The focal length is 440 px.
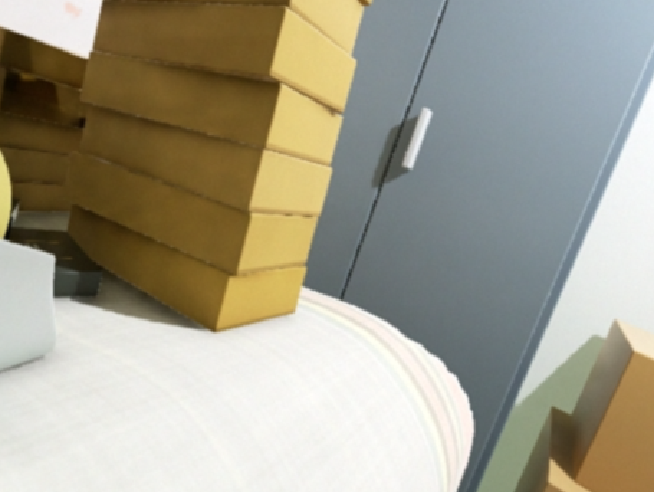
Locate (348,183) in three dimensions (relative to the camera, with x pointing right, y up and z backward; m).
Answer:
(0.056, 0.170, -1.184)

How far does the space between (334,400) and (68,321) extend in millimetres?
186

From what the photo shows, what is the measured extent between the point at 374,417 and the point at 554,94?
89.2 centimetres

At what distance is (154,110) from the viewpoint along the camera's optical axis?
34.3cm

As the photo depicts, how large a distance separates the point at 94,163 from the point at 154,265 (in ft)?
0.37

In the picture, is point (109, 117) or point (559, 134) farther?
point (559, 134)

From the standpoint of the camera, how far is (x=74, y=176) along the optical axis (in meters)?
0.39

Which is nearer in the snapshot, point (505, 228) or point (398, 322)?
point (505, 228)

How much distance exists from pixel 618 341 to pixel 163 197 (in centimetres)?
119.1

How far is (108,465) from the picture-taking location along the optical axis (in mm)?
178

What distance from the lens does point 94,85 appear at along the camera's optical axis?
1.226 ft

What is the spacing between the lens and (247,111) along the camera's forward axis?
0.30 meters

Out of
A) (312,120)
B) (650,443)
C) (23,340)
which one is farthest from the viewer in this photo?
(650,443)

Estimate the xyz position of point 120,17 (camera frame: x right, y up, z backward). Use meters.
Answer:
(-0.178, 0.195, -0.358)

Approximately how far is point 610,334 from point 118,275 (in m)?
1.34

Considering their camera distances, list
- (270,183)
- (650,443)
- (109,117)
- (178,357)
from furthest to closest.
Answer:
(650,443)
(109,117)
(270,183)
(178,357)

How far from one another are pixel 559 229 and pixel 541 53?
38.5cm

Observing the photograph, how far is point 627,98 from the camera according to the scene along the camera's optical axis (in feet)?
2.94

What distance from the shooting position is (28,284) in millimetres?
220

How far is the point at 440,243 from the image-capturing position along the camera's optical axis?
1.08 meters

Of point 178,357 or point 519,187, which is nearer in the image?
point 178,357

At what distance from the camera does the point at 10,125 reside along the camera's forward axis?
422 millimetres

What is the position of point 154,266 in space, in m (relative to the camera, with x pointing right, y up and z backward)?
(-0.140, -0.016, -0.356)
